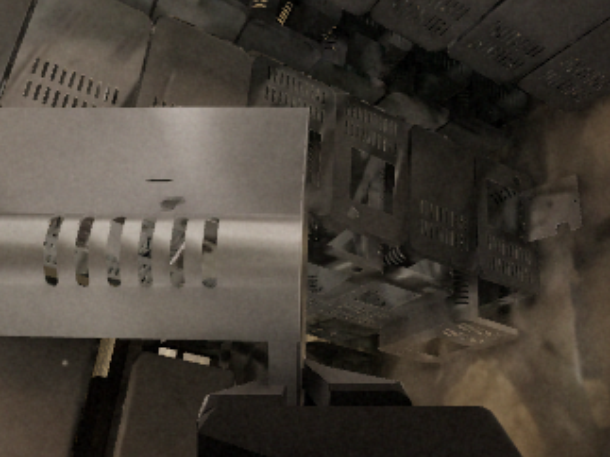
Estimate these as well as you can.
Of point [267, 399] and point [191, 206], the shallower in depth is point [267, 399].
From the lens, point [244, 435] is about one hundred sixteen millimetres away.
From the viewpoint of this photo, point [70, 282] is one hundred thirty-eight millimetres away.
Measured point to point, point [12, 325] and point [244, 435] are seventy-four millimetres apart.
